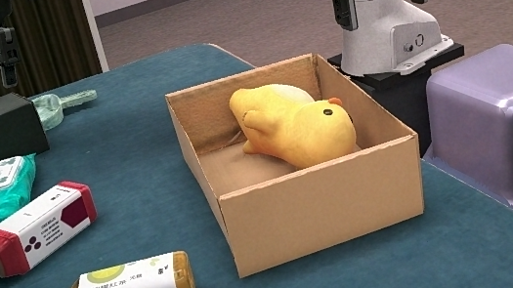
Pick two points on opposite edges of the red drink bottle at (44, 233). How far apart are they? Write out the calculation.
Real size ~ 7.3 cm
Opposite edges: (25, 206), (56, 249)
Size in pixels = sqrt((56 - 25)**2 + (249 - 206)**2) = 53 px
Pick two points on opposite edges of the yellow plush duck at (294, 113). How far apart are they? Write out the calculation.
Real size ~ 10.8 cm
Opposite edges: (282, 158), (301, 89)
Size in pixels = sqrt((301 - 282)**2 + (158 - 89)**2) = 72 px
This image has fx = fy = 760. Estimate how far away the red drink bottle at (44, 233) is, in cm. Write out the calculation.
Depth = focal length * real size / size in pixels = 760 * 7.3 / 53 = 104.7 cm
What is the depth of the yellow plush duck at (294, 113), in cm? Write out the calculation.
Depth = focal length * real size / size in pixels = 760 * 10.8 / 72 = 114.0 cm
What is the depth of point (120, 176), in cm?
120.6
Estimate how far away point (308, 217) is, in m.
0.915
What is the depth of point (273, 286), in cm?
88.8
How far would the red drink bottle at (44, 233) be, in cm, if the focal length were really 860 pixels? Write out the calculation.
Depth = focal length * real size / size in pixels = 860 * 7.3 / 53 = 118.5 cm
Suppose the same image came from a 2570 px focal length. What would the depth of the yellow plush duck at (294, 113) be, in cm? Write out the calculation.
Depth = focal length * real size / size in pixels = 2570 * 10.8 / 72 = 385.5 cm
